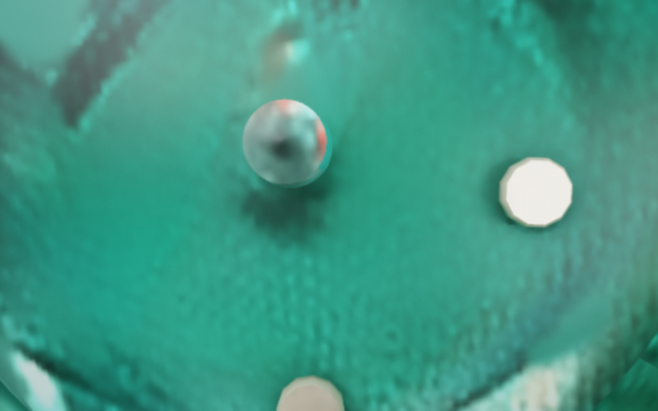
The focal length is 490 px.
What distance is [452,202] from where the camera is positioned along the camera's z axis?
4.58 inches

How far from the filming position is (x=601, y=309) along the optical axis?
0.12 metres

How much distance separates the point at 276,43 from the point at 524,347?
94 millimetres

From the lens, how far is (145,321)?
0.12 m

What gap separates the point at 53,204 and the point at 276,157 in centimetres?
5.9

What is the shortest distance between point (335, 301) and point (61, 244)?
0.226ft

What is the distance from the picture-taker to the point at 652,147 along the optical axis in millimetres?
115

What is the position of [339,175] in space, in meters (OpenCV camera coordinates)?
(0.003, -0.007, 0.117)

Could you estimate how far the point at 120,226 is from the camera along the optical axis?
0.12 meters

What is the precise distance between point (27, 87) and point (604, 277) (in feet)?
0.48

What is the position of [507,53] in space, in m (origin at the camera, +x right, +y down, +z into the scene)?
(0.042, -0.036, 0.114)

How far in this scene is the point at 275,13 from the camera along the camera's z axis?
11.5 centimetres

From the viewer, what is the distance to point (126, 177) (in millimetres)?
118

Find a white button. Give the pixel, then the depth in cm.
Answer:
(519,196), 11.0 cm

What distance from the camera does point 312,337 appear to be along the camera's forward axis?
0.390 ft
